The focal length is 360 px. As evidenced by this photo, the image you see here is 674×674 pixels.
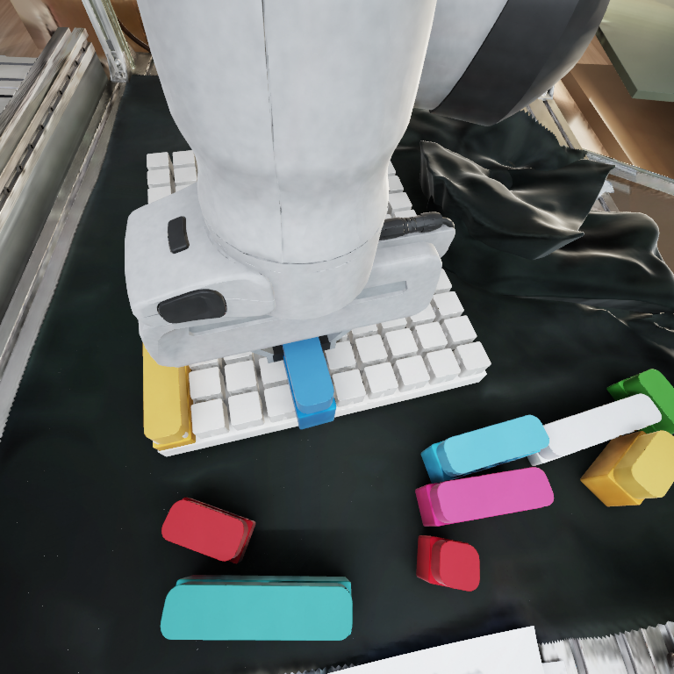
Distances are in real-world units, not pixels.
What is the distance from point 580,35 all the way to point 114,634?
1.503ft

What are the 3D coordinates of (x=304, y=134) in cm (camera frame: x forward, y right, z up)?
(10.1, -0.9, 5.7)

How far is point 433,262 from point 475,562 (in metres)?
0.215

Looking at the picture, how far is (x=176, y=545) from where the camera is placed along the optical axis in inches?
11.85

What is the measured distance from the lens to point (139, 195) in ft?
1.602

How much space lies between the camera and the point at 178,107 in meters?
0.108

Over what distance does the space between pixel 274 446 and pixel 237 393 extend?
0.062 metres

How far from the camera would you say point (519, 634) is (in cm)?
26.8

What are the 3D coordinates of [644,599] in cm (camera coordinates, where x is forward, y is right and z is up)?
(30.4, 26.1, -22.3)

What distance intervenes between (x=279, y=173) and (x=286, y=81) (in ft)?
0.087

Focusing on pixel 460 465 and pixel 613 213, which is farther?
pixel 613 213

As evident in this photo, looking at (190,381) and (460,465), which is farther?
(190,381)

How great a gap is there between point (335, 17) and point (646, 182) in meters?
1.016

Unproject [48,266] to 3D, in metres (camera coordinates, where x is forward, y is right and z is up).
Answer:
(0.426, -0.342, 0.084)

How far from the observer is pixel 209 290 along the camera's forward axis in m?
0.163

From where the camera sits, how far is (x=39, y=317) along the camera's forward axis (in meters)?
0.393

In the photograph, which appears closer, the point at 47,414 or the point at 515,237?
the point at 47,414

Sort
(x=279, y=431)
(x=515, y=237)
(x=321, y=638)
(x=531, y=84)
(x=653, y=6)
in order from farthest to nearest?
(x=653, y=6)
(x=515, y=237)
(x=279, y=431)
(x=321, y=638)
(x=531, y=84)

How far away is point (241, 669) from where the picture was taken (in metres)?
0.267

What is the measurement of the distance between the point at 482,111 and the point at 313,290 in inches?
4.82

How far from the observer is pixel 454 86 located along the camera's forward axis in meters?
0.166

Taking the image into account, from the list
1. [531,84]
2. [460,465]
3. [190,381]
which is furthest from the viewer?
[190,381]

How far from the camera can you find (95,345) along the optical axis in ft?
1.251
